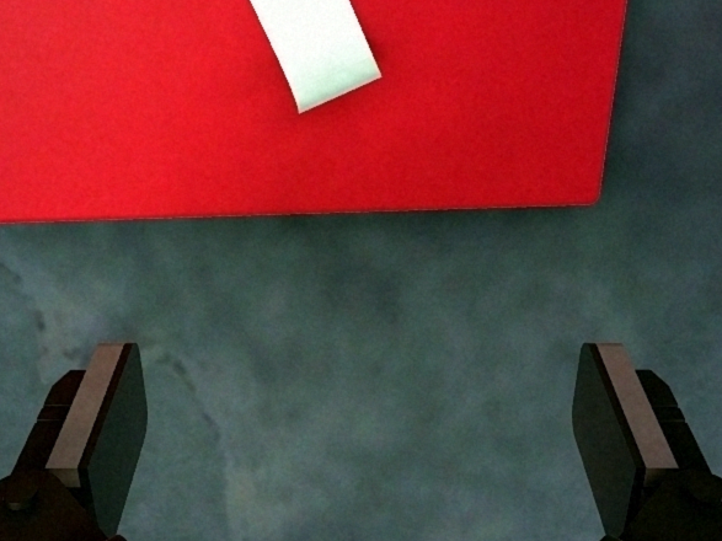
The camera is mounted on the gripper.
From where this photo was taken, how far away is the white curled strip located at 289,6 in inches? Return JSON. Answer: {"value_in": 7.3}
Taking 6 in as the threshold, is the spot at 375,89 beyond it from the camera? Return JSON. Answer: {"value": true}
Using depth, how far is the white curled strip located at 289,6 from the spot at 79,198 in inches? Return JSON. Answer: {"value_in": 2.4}
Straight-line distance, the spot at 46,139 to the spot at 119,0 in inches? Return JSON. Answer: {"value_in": 1.3}
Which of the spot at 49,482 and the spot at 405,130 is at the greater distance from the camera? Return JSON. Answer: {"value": "spot at 405,130"}
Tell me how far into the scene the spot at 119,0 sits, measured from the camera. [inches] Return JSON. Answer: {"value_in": 7.1}
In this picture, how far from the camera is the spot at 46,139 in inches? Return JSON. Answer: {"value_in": 7.5}
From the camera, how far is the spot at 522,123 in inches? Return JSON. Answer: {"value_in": 8.0}
